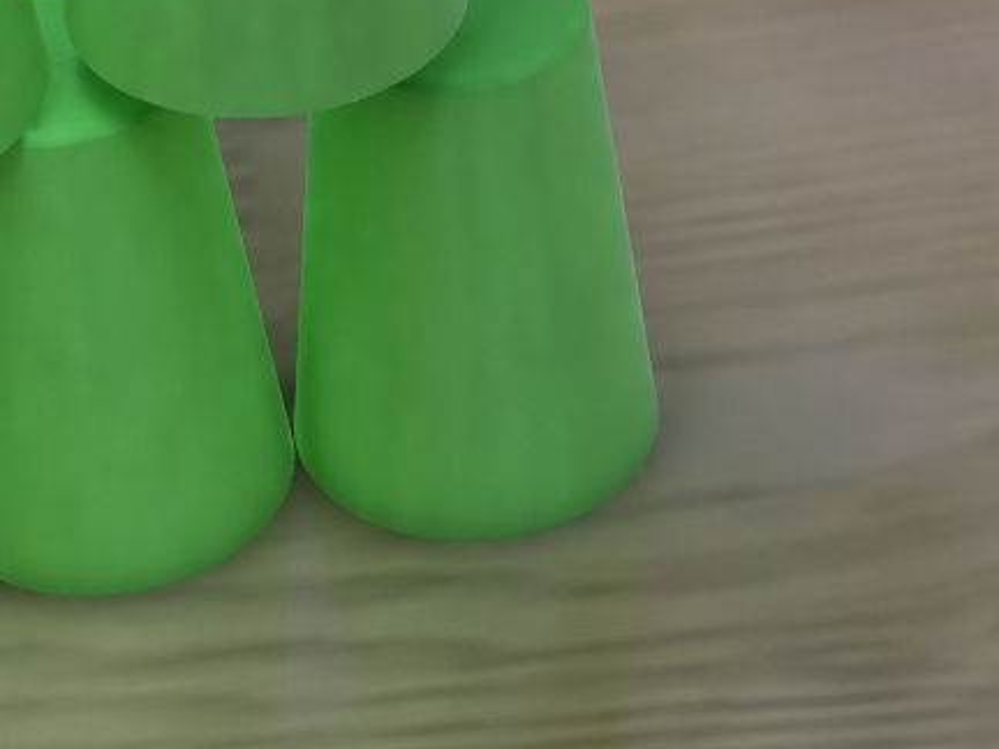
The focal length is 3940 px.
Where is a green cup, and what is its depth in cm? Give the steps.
Location: (405, 366)
Edges: (301, 265), (624, 210)
Size in the image = √((624 − 301)² + (265 − 210)²) = 328 px
True size ≈ 5.3 cm
Depth = focal length × true size ÷ size in the image = 3940 × 5.3 ÷ 328 = 63.7 cm
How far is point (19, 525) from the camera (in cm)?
62.7
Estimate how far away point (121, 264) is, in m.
0.600
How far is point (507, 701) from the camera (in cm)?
61.2
